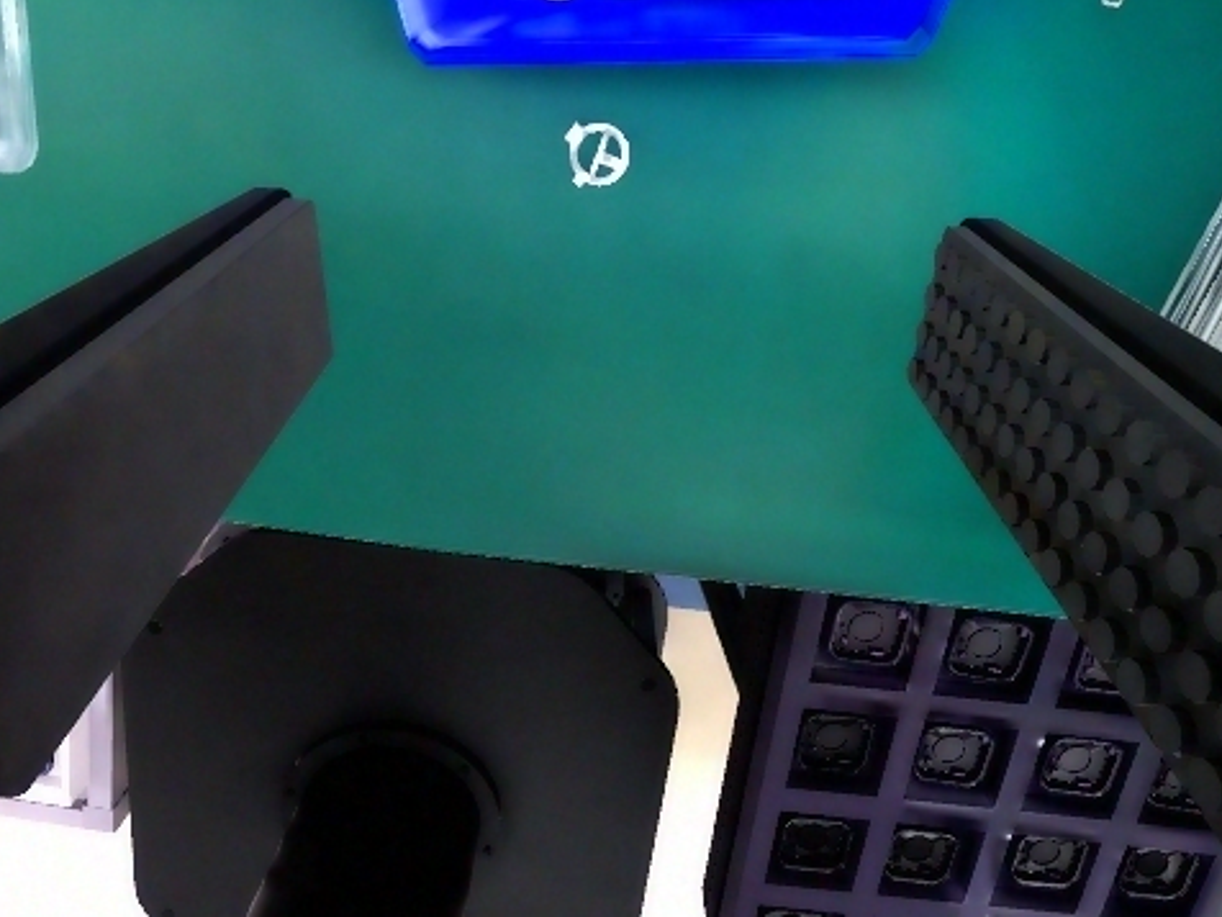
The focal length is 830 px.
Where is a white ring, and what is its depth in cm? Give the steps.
Pixel: (617, 165)
Endpoints: (595, 123), (600, 184)
Size in the image = √((600 - 595)² + (184 - 123)²) = 61 px
Actual size ≈ 1.7 cm
Distance = focal length × actual size / size in the image = 830 × 1.7 / 61 = 23.1 cm
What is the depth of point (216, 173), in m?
0.237
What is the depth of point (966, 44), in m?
0.224
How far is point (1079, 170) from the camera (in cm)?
23.3
